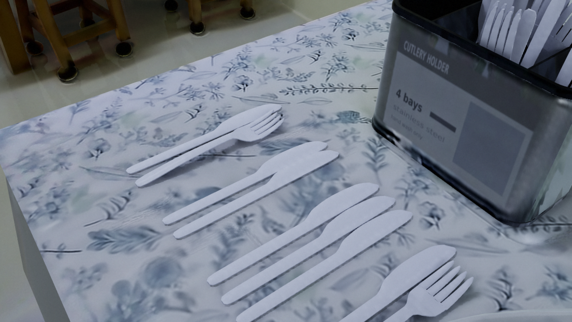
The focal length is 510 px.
The spot at pixel column 296, row 235 — depth? Give it in centimetres.
The camera sees the spot at pixel column 296, row 235 at a depth of 41.0 centimetres.
Now determine: the stool at column 40, row 20 or the spot at pixel column 313, row 213, which is farther from the camera?
In terms of distance to the camera, between the stool at column 40, row 20 and the spot at pixel column 313, row 213 the larger belongs to the stool at column 40, row 20.
Which one is farther, camera-wise: the white plastic knife at column 283, row 163 or the white plastic fork at column 422, row 305?
Of the pair the white plastic knife at column 283, row 163 and the white plastic fork at column 422, row 305, the one farther out is the white plastic knife.
